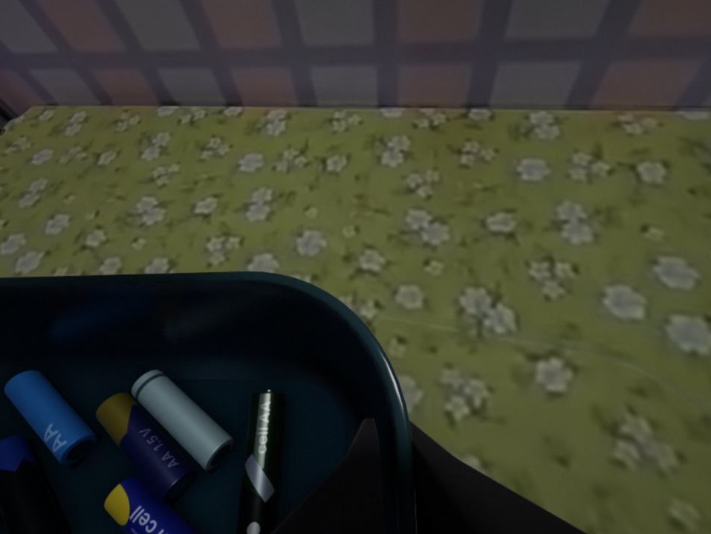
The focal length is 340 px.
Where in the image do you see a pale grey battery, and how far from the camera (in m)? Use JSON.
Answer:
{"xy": [180, 410], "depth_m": 0.136}

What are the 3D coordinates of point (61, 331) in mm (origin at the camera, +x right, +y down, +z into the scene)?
(-126, 28, 143)

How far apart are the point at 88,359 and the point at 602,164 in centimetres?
33.6

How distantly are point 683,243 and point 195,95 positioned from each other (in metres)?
0.410

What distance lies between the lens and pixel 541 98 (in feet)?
0.904

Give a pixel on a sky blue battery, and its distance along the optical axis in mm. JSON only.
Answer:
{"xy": [50, 416], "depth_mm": 141}

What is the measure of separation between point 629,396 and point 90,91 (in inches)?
20.42

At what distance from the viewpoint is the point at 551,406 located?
17.4 centimetres

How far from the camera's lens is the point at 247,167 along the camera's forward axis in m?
0.290

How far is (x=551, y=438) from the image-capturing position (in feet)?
0.549

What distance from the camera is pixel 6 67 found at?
347 mm

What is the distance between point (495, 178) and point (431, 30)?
0.387ft

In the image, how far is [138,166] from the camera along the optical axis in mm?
309

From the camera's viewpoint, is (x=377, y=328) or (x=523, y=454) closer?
(x=523, y=454)

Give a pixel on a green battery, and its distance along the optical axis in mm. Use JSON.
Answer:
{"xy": [256, 458], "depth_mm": 124}

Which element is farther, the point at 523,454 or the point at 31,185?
the point at 31,185

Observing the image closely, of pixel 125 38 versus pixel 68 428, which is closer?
pixel 68 428

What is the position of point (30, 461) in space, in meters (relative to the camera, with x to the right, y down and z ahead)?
(-0.135, 0.081, 0.138)

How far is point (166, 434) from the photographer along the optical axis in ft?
0.475

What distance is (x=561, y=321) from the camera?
195 millimetres
